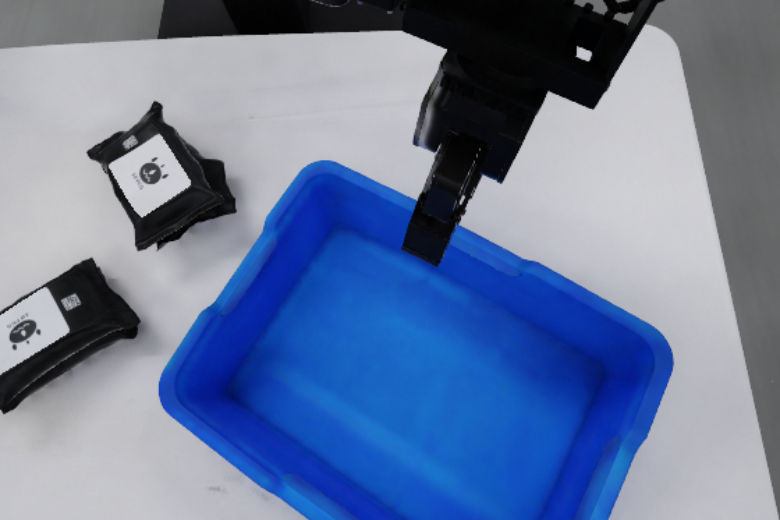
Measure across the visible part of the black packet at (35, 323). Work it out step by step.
Physical size ≈ 7.0 cm
Edges: (19, 297), (59, 362)
Apparent size = √((59 − 19)² + (362 − 297)²) = 76 px
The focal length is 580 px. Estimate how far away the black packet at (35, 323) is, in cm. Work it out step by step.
Distance = focal length × physical size / apparent size = 580 × 7.0 / 76 = 53.4 cm
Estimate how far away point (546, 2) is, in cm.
26.9
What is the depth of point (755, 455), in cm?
44.5
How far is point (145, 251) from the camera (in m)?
0.57
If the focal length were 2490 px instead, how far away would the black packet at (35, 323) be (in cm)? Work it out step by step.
Distance = focal length × physical size / apparent size = 2490 × 7.0 / 76 = 229.3 cm
